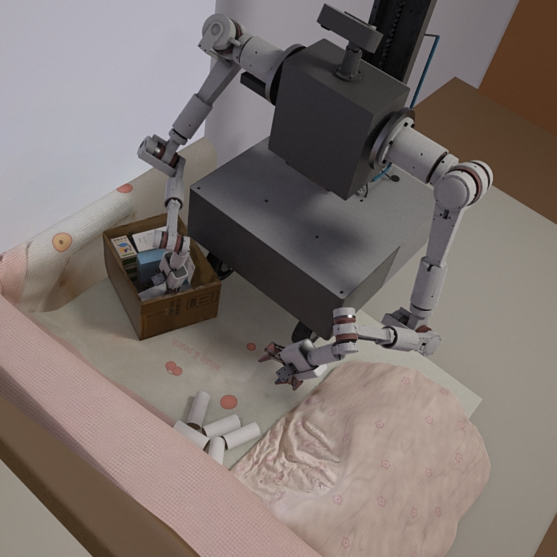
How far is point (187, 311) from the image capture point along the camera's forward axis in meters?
1.941

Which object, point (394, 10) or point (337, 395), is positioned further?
point (337, 395)

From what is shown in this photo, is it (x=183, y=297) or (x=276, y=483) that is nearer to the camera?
(x=276, y=483)

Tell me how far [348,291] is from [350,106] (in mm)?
473

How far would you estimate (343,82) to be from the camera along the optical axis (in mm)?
1516

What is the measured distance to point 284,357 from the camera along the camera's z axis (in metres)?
1.485

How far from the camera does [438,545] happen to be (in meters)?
1.619

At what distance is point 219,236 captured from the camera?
1862mm

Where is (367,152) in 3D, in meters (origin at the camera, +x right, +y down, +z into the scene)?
(0.219, -0.310, 1.575)

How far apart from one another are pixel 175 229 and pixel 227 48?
19.39 inches

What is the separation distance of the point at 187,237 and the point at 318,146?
0.412 metres

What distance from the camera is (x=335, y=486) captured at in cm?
153.3

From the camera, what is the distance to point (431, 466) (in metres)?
1.663

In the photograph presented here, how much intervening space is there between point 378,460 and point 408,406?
0.687 feet

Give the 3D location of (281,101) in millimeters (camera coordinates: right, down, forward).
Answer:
(8, -445, 1619)

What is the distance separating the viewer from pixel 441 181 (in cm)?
143.2

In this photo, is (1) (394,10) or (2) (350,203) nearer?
(1) (394,10)

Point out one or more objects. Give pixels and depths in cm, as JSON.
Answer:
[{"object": "white paper tube", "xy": [239, 436], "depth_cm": 176.6}]
